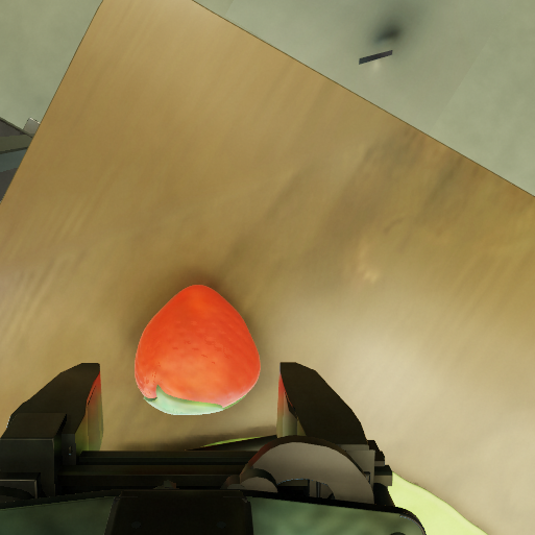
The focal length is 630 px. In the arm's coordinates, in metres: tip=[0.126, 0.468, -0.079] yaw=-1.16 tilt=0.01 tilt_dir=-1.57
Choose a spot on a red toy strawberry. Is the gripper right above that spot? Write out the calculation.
Red toy strawberry: at (212, 345)
Going straight down, the gripper lands at: (192, 382)
Gap right in the picture ≈ 0.007 m
Gap up in the picture ≈ 0.010 m
Picture right, in the arm's axes = (cos(yaw), sin(yaw)) = (cos(-1.16), sin(-1.16)) = (0.399, -0.917)
Picture up, in the arm's axes = (-sin(yaw), cos(yaw)) = (0.917, 0.399)
Move = gap right × picture right + gap up × picture up = 0.007 × (0.399, -0.917) + 0.010 × (0.917, 0.399) = (0.012, -0.002) m
Target = tip + move = (0.126, 0.468) + (0.012, -0.002) = (0.138, 0.466) m
Distance to move = √(0.012² + (-0.002)²) = 0.012 m
Lined up (within 0.02 m)? 0.012 < 0.02, so yes
